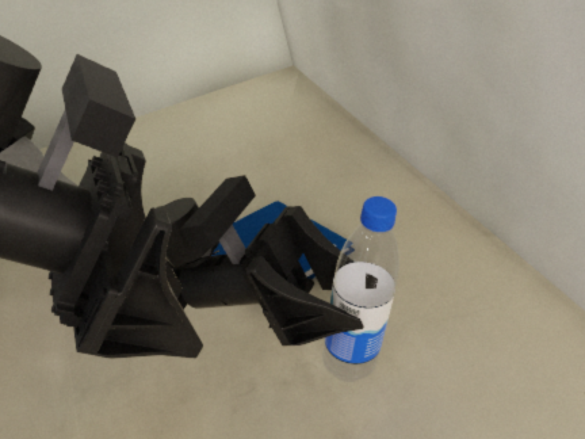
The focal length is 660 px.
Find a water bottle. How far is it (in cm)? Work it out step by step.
Pixel: (358, 270)
Edge pixels: (330, 296), (389, 310)
Size in pixels = √((389 - 330)² + (310 - 296)²) = 61 px
True size ≈ 6.0 cm
Depth = focal length × true size / size in pixels = 660 × 6.0 / 61 = 64.9 cm
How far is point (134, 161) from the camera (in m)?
0.47
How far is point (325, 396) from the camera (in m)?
0.73
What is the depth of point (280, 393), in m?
0.74
